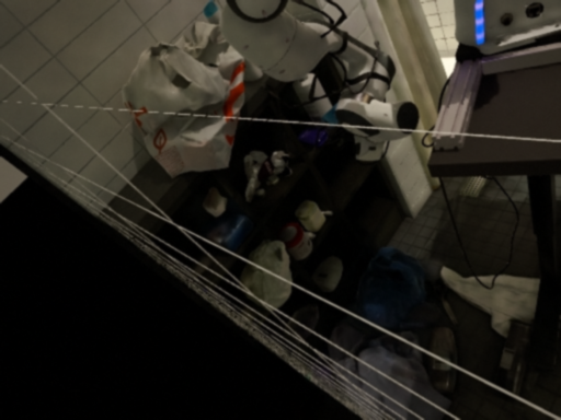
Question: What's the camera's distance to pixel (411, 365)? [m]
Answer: approx. 1.25 m

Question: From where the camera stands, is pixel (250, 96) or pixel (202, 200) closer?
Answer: pixel (250, 96)

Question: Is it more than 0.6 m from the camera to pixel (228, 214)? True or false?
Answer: true

